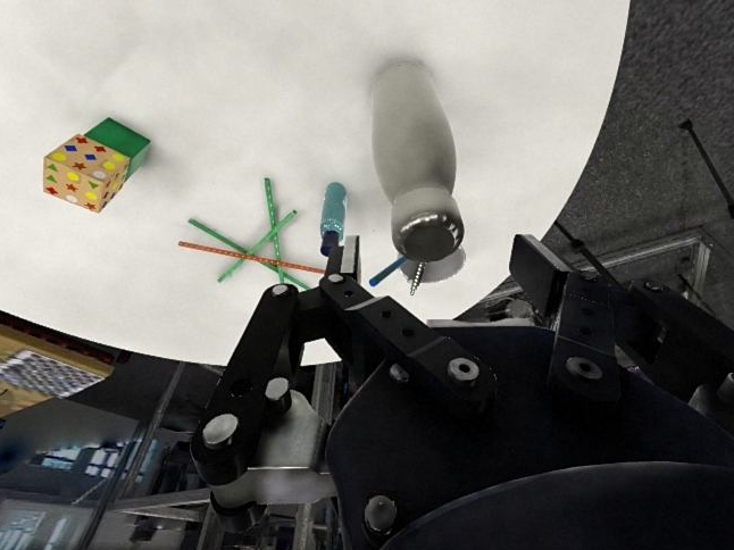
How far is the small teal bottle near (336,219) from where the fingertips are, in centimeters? 25.0 centimeters
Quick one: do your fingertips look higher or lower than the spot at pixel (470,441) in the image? Higher
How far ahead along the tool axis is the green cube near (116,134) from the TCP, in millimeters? 259 millimeters
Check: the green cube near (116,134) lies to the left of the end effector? Yes
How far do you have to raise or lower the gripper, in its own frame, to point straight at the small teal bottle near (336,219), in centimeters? Down by 7.5 centimeters
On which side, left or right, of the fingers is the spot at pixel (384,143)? Left
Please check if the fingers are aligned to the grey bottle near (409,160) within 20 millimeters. No
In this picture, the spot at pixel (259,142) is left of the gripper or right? Left
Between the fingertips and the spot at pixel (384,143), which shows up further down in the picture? The fingertips
